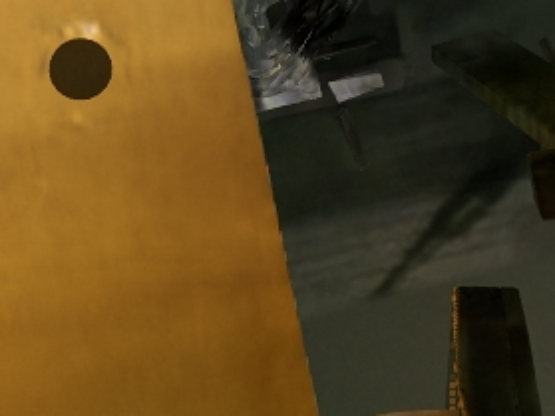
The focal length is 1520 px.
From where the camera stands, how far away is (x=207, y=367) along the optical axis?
246 mm

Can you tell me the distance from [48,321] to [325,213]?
0.944m

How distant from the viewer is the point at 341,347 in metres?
1.219

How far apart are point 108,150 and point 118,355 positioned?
3.4 cm

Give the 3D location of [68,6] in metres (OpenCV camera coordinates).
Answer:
(-0.030, -0.029, 0.223)

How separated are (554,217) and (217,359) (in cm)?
12.8

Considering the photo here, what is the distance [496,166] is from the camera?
3.927ft

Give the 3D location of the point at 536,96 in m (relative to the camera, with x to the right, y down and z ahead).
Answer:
(0.068, -0.030, 0.400)

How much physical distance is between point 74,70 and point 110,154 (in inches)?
0.55

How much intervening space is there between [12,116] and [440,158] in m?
0.973

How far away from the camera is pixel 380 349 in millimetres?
1227

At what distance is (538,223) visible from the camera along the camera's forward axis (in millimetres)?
1221

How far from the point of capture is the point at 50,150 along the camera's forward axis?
229mm

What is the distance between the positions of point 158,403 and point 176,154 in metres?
0.042

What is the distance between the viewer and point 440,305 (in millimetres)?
1226

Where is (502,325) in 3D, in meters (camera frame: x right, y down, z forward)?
(0.023, 0.012, 0.156)

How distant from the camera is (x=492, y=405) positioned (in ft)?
0.459

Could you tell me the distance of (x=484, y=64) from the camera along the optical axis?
444mm
